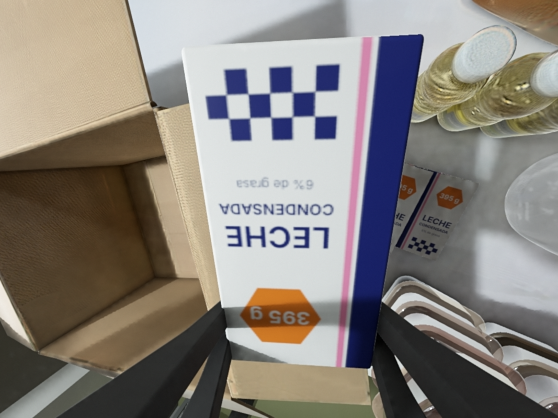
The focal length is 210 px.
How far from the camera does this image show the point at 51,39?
187mm

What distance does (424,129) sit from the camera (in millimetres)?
292

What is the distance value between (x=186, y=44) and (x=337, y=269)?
0.472 m

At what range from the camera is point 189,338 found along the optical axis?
0.066 metres

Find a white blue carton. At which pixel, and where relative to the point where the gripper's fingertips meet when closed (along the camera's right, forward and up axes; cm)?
(287, 192), offset (-0.7, -3.7, 5.0)

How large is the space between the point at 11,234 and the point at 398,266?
613 millimetres

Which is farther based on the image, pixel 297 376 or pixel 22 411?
pixel 22 411

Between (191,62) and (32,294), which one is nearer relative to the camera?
(191,62)

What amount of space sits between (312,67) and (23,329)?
0.548m

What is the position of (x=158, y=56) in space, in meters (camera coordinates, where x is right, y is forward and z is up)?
(-0.222, 0.404, 0.283)

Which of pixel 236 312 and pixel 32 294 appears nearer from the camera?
pixel 236 312

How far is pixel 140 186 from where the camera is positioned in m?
0.491

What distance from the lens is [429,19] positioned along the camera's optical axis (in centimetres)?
26.3

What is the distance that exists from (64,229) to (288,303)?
50.2 cm

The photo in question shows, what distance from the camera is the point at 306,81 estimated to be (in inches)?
2.16

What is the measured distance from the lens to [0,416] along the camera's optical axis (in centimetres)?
90.0

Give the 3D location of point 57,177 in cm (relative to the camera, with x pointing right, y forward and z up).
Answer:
(-39.3, 39.6, 5.6)

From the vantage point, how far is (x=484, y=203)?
0.289 meters
